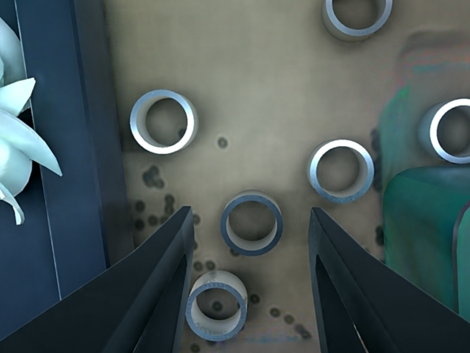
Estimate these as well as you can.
- Work out how far left or right the white impeller at <15, 157> is from the claw. No need to be exact. Use a full sentence.
- Measured sideways from the fingers, the position of the white impeller at <15, 157> is 7 cm to the left.
- Lateral offset, tool tip to point <89, 83>? No need to be exact. Use a full sentence.
- The lateral offset of point <89, 83> from the gripper fingertips is 5 cm to the left.
- How far ahead of your fingertips is the silver ring at <261, 246>, counting only the way the gripper faces? No need to be exact. Use a full sentence.
- In the gripper's forward direction, the gap from the tips to the silver ring at <261, 246> measures 1 cm.
